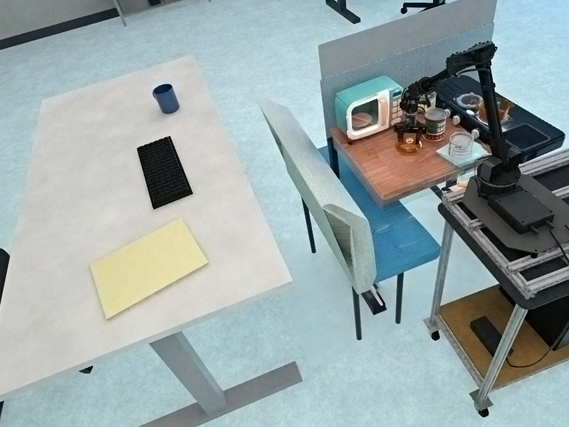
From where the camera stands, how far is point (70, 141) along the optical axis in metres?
1.67

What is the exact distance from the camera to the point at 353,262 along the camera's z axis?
119.0 centimetres

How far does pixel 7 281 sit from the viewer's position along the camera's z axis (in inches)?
46.72

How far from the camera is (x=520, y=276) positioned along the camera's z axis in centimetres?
93.5

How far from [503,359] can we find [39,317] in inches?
48.65

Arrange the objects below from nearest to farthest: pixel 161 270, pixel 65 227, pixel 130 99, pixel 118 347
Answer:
pixel 118 347, pixel 161 270, pixel 65 227, pixel 130 99

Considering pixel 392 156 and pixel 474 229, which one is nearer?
pixel 474 229

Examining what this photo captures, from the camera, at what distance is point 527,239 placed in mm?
949

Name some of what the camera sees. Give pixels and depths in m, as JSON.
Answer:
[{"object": "black keyboard", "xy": [169, 189], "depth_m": 1.330}, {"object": "turquoise toy microwave", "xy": [370, 114], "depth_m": 1.363}, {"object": "tomato sauce can", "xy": [436, 126], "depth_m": 1.304}, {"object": "dark blue mug", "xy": [163, 98], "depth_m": 1.635}]

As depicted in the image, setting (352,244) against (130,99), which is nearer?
(352,244)

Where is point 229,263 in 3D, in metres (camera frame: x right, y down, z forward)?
(-0.146, 0.131, 1.098)

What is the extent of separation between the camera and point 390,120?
4.596 feet

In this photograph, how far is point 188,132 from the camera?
61.90 inches

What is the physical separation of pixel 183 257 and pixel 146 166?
0.46 meters

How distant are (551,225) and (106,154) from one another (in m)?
1.44

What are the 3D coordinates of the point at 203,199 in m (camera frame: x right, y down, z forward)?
(-0.251, -0.045, 1.292)

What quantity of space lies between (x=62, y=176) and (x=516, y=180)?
1.46 metres

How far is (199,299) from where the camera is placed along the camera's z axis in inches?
40.75
